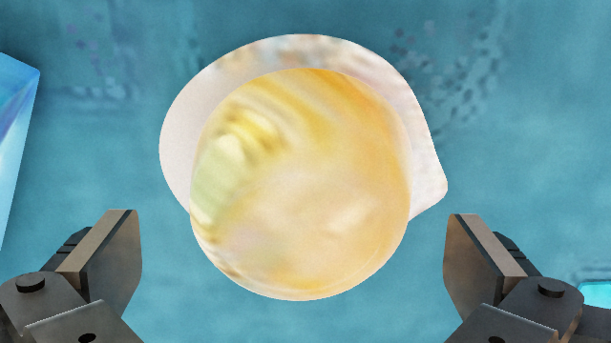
farther one between pixel 290,131 and pixel 22,110	Pixel 22,110
depth to pixel 215,262	16.2 cm
the round container at 284,197/pixel 414,121 farther from lens	Pixel 414,121
pixel 360,126 z-depth	15.2 cm
camera range to pixel 241,111	15.8 cm
direct distance pixel 241,111–the round container at 284,197	3.0 cm
